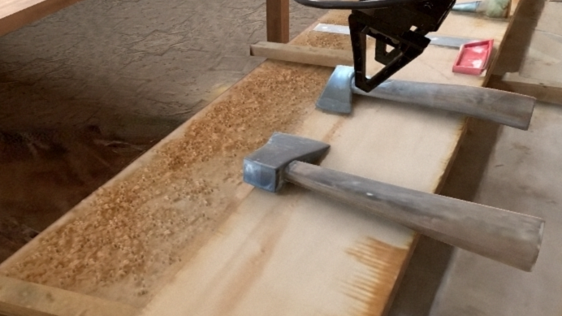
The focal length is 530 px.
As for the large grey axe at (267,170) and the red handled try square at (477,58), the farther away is the red handled try square.
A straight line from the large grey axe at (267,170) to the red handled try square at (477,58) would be 46.3cm long.
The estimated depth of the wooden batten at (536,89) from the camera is 90.5cm.
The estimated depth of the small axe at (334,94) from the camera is 80.8cm.
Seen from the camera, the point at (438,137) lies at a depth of 73.8cm.
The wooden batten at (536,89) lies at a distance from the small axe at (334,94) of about 33.1cm.
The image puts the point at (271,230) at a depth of 59.4cm.
